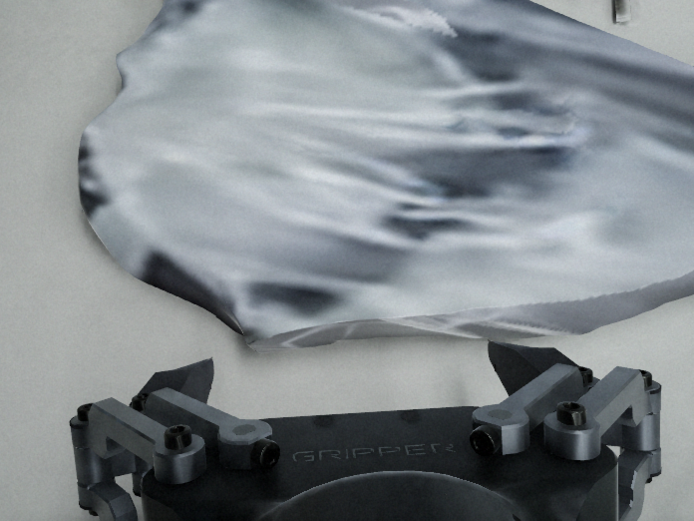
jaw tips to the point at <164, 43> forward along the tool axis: 3.2 inches
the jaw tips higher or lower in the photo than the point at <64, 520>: higher
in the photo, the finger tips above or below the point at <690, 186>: below
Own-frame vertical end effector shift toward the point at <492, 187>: up
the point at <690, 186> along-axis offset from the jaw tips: 1.4 inches
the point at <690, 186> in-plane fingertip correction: 6.1 inches to the right, 2.4 inches up
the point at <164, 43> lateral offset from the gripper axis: 3.5 inches to the left
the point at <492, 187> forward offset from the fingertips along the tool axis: 1.6 inches
